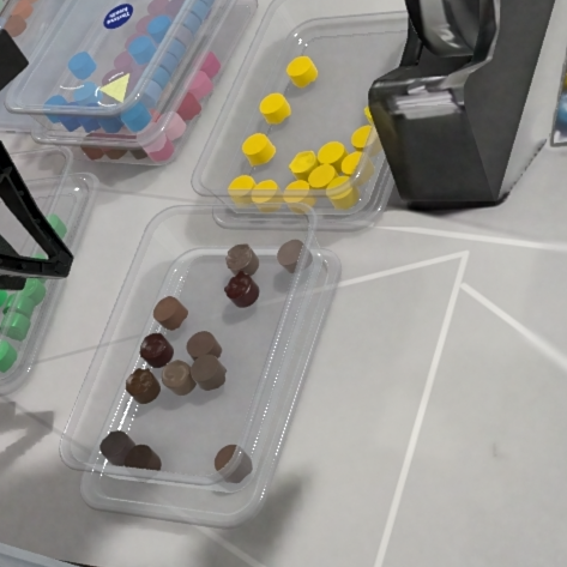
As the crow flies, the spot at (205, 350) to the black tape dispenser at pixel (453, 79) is twenty centimetres.
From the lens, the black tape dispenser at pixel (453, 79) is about sixty-nine centimetres away.
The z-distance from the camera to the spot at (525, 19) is seventy-five centimetres.
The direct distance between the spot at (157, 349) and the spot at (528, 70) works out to twenty-seven centimetres.
